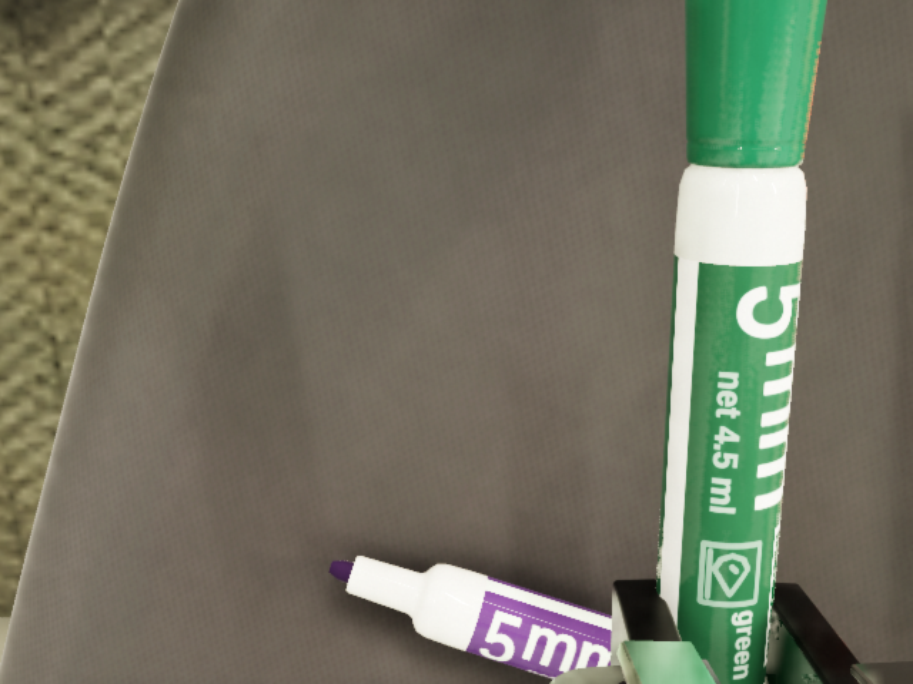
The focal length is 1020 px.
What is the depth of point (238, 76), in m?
0.234
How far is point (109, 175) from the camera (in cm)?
98.9
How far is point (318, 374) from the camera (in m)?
0.240
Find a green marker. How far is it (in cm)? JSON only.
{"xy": [731, 422], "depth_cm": 14.1}
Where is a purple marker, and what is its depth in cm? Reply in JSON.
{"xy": [542, 643], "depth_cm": 22.6}
